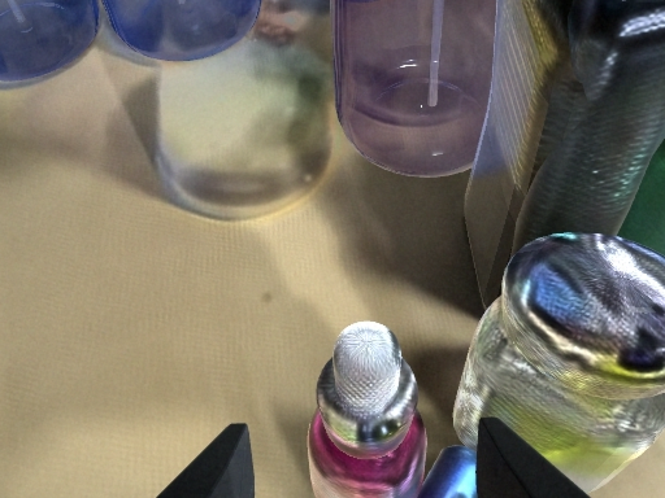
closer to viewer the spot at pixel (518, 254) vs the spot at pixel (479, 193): The spot at pixel (518, 254)
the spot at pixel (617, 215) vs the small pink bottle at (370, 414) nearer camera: The small pink bottle at (370, 414)
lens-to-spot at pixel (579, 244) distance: 0.144 metres
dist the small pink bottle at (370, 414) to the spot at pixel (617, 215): 0.083 metres
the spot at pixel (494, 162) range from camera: 0.206 metres
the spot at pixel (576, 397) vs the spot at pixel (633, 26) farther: The spot at pixel (576, 397)
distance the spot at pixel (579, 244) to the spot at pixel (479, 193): 0.084 metres
